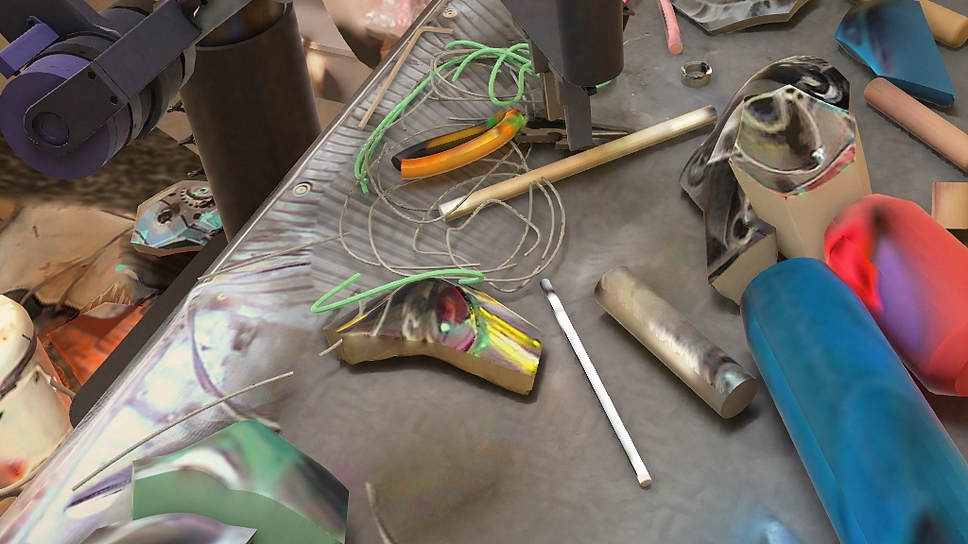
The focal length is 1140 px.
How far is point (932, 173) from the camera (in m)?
0.930
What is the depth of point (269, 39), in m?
1.301
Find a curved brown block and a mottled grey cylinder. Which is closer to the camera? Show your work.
Curved brown block: at (428, 304), depth ≈ 83.7 cm
Mottled grey cylinder: at (707, 380), depth ≈ 75.8 cm
Comparison: 75.8 < 83.7
Answer: mottled grey cylinder
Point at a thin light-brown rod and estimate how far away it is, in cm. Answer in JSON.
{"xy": [362, 124], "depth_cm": 103.2}
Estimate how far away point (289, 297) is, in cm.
89.7
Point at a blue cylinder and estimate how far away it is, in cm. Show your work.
Pixel: (890, 441)
Opposite edges: (792, 441), (915, 383)
Size in pixels = √((915 - 792)² + (441 - 383)²) = 136 px
True size ≈ 8.0 cm
Distance from the camera = focal length · true size / size in pixels = 1140 · 8.0 / 136 = 67.1 cm
